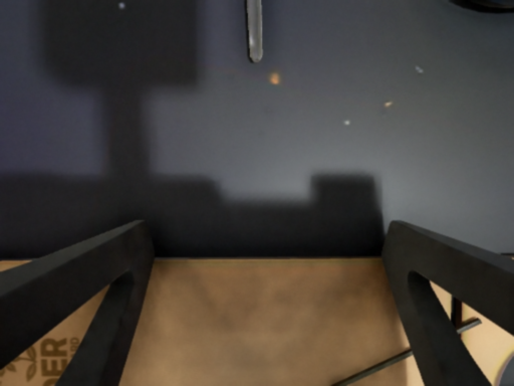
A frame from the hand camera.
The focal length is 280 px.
tool-frame planar gripper move to the paintbrush seen at (256, 37): Left by 0.4 centimeters, up by 5.3 centimeters
end effector move to the spot at pixel (176, 71) (L/R, U/D, F/B): Left by 2.9 centimeters, up by 4.4 centimeters, forward by 2.7 centimeters
the spot at pixel (8, 59) or the spot at pixel (236, 192) nearest fingertips: The spot at pixel (236, 192)
